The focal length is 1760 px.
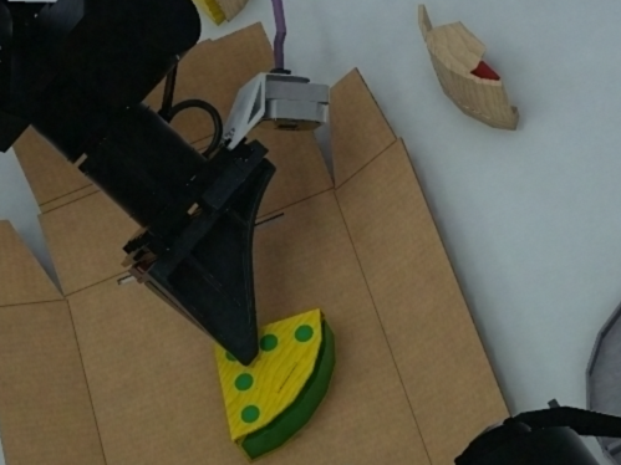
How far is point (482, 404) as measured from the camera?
3.369 ft

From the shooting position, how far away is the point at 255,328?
1064mm

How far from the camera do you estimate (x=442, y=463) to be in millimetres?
1034

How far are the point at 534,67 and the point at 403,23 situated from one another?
105mm

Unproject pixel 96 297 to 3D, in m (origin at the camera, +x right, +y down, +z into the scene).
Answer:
(-0.142, 0.043, 1.171)

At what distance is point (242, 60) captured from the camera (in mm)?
1171

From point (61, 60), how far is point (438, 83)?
0.298 meters

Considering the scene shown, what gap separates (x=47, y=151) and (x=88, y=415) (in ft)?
0.610

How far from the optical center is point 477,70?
1167 millimetres

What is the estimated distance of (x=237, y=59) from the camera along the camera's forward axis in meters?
1.171

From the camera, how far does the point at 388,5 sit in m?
1.235

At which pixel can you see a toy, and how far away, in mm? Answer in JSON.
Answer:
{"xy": [265, 391], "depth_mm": 1056}

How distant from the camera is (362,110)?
1152 mm

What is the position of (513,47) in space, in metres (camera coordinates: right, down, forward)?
(0.137, -0.125, 1.185)

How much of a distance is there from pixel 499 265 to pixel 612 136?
0.115 m
